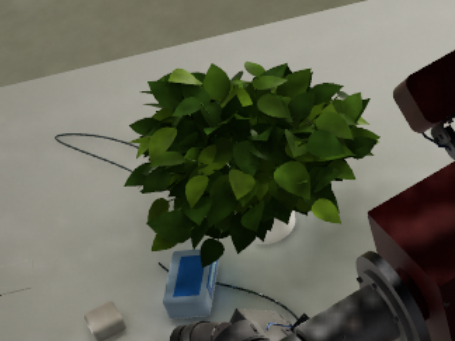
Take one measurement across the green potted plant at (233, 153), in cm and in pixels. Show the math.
Actual span ≈ 43.6 cm
Edge pixels: (132, 186), (362, 113)
Span in the image = √((362 − 132)² + (186 − 113)²) = 241 px
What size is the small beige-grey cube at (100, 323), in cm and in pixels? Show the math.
Actual span ≈ 6.0 cm
Edge pixels: (90, 329), (119, 314)
Span in the image = √((119 − 90)² + (329 − 314)²) = 33 px
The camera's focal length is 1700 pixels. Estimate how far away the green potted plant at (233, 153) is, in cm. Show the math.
Distance from the camera = focal length × actual span ÷ span in the image = 1700 × 43.6 ÷ 241 = 307.6 cm
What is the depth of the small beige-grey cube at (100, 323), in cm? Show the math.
Distance from the camera = focal length × actual span ÷ span in the image = 1700 × 6.0 ÷ 33 = 309.1 cm
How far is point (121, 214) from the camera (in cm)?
333.2
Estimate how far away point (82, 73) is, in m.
3.67
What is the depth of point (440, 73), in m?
2.10
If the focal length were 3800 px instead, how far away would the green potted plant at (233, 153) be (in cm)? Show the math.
Distance from the camera = focal length × actual span ÷ span in the image = 3800 × 43.6 ÷ 241 = 687.5 cm
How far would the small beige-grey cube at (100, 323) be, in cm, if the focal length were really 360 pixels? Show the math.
Distance from the camera = focal length × actual span ÷ span in the image = 360 × 6.0 ÷ 33 = 65.5 cm
